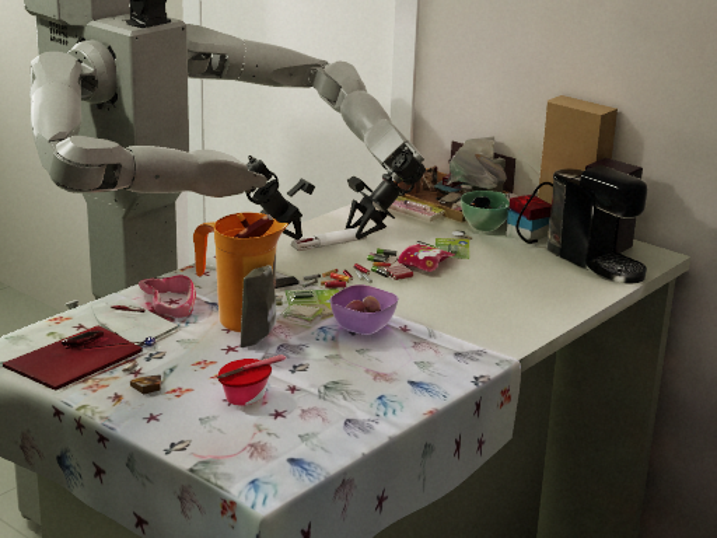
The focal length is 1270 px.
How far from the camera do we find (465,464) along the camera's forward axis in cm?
256.2

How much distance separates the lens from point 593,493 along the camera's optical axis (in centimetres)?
355.3

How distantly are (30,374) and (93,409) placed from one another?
0.597 ft

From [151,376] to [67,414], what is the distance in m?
0.185

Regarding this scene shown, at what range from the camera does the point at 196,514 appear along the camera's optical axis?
2.230 metres

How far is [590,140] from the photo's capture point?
10.386 ft

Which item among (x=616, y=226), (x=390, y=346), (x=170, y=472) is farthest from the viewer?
(x=616, y=226)

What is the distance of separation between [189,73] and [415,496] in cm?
143.6

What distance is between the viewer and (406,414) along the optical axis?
2.420 m

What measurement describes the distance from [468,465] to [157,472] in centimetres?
65.6

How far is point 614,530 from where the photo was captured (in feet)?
11.619

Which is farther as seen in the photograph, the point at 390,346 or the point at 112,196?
the point at 112,196

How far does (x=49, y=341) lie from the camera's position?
264.6cm

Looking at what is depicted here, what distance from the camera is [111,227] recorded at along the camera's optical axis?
3.322m

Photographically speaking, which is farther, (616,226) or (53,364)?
(616,226)

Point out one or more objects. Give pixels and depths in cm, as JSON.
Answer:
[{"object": "orange jug", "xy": [234, 234], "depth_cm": 273.8}, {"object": "milky plastic bag", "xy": [478, 159], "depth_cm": 333.5}, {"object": "coffee machine", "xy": [597, 206], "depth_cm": 300.6}]

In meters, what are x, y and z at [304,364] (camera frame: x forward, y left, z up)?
(2.587, 0.110, -0.196)

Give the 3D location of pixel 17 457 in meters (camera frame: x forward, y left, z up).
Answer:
(2.541, 0.683, -0.377)
